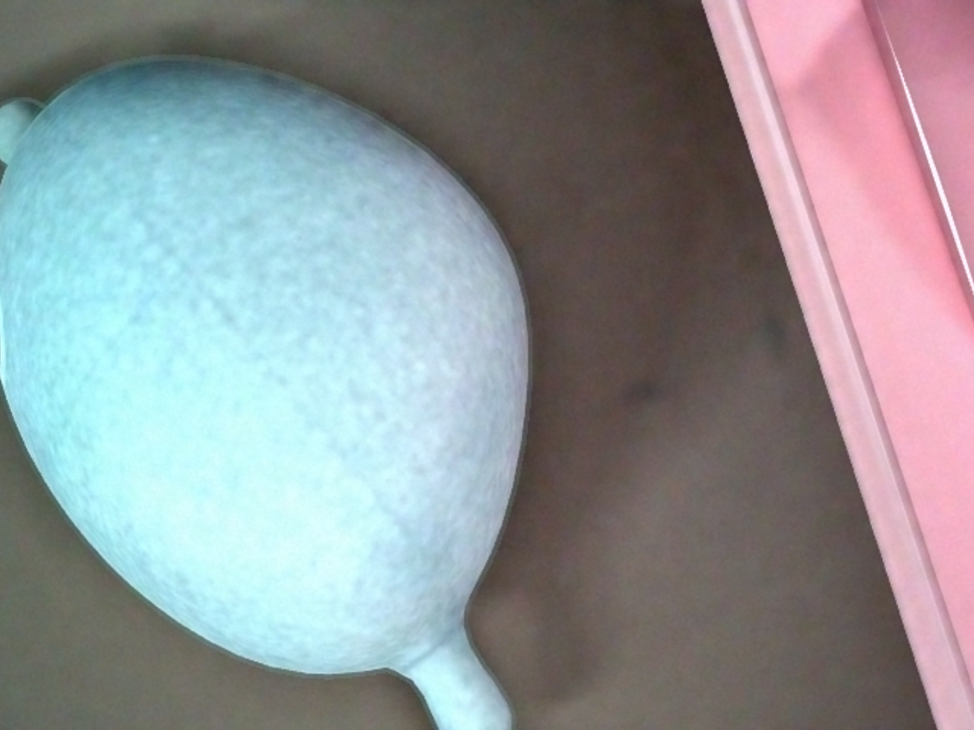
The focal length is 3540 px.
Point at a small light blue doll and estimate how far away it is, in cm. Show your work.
Pixel: (358, 311)
Endpoints: (239, 661), (267, 68)
Span in the image = √((267 - 239)² + (661 - 68)²) = 594 px
Physical span ≈ 8.1 cm
Distance from the camera = focal length × physical span / span in the image = 3540 × 8.1 / 594 = 48.3 cm
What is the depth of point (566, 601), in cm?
49.4
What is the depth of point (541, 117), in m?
0.53
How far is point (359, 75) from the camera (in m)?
0.54
